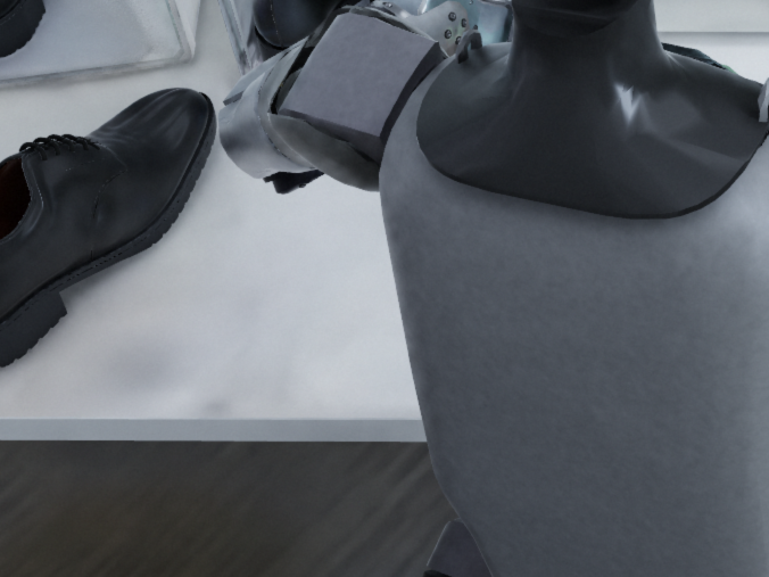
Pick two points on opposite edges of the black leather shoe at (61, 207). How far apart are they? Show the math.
True size ≈ 11.4 cm
Edges: (15, 153), (111, 266)
Apparent size = √((111 − 15)² + (266 − 153)²) = 148 px
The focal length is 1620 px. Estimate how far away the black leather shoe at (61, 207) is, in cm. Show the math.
Depth = focal length × true size / apparent size = 1620 × 11.4 / 148 = 124.8 cm
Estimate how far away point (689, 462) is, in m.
0.726
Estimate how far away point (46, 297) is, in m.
1.182
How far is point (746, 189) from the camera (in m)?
0.662
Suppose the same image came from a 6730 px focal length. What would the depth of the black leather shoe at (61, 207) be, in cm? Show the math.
Depth = focal length × true size / apparent size = 6730 × 11.4 / 148 = 518.4 cm
